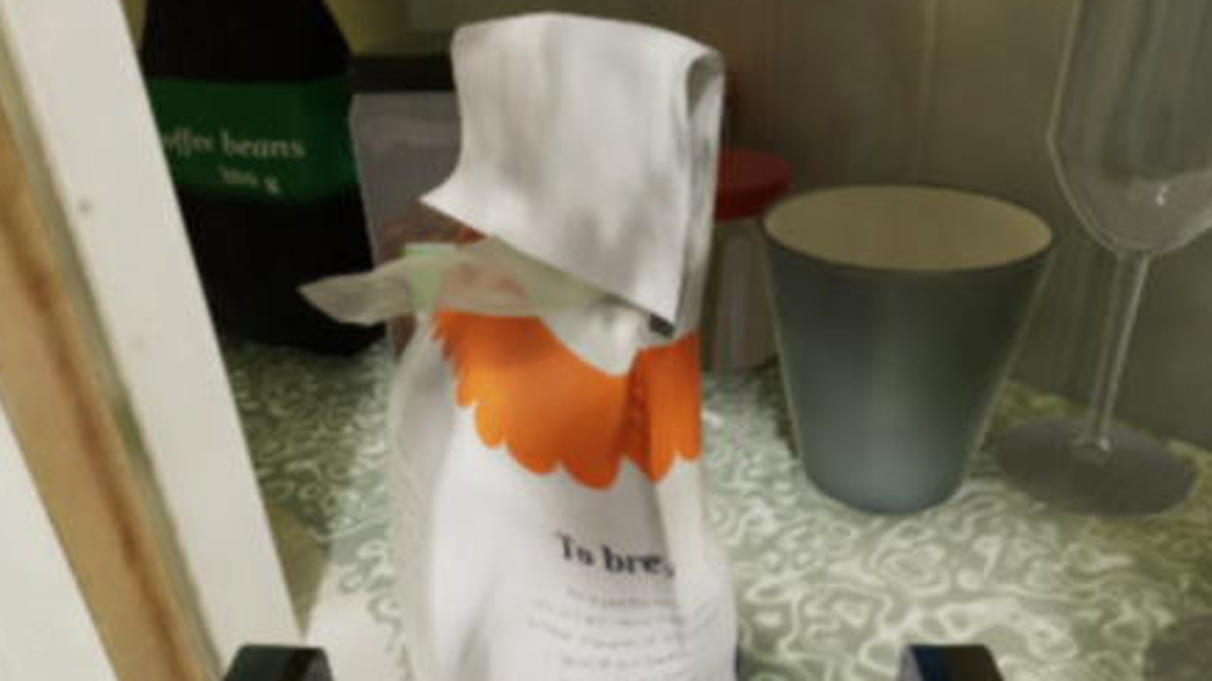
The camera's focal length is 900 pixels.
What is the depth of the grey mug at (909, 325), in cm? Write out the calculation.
Physical size ≈ 12.6 cm
Edges: (909, 181), (909, 514)
Apparent size = 514 − 181 = 333 px
Distance from the camera = focal length × physical size ÷ apparent size = 900 × 12.6 ÷ 333 = 34.1 cm
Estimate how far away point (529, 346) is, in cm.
18.1
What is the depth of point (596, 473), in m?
0.171
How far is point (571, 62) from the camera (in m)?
0.157
